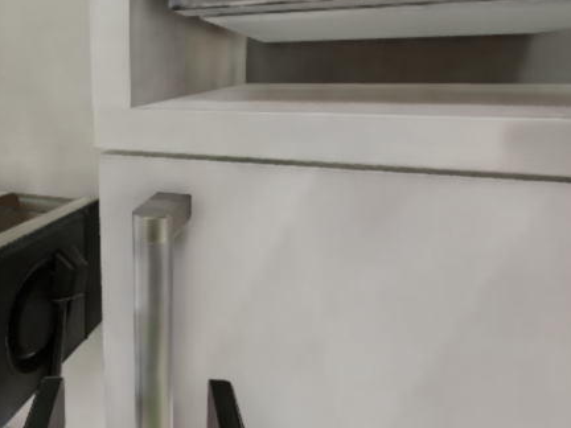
The surface at column 33, row 127 appears at a camera distance of 55 cm.
In camera coordinates, the surface at column 352, row 263 has a depth of 19 cm.
The distance from the surface at column 390, row 209 to the surface at column 357, row 268 is 3 cm.
The actual distance between the surface at column 366, row 326 and the surface at column 352, row 263 is close to 3 cm.
